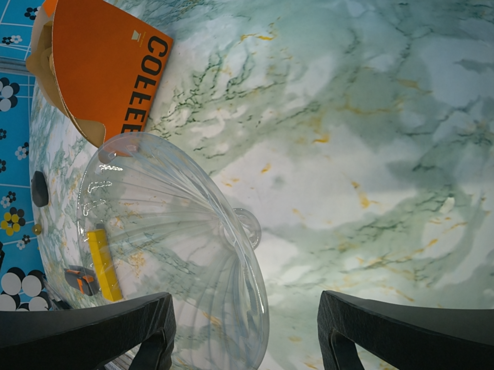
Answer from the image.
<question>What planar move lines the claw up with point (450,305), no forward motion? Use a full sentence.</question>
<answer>The alignment correction needed for point (450,305) in the tool frame is 12.6 centimeters to the right and 3.5 centimeters down.</answer>
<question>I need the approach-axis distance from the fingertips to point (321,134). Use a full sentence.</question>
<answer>Point (321,134) lies ahead of the gripper tips, along the gripper axis, by 6.5 centimeters.</answer>
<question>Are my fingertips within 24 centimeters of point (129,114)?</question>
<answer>Yes</answer>
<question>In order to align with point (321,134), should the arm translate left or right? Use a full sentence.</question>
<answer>With the gripper as reference, point (321,134) sits to the right.</answer>
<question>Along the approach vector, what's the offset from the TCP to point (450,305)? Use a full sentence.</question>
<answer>The fingertips would come level with point (450,305) after a forward move of 2.3 centimeters.</answer>
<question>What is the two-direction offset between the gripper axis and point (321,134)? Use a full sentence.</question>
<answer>Aligning the claw with point (321,134) in the gripper frame takes 4.2 centimeters to the right and 6.5 centimeters up.</answer>
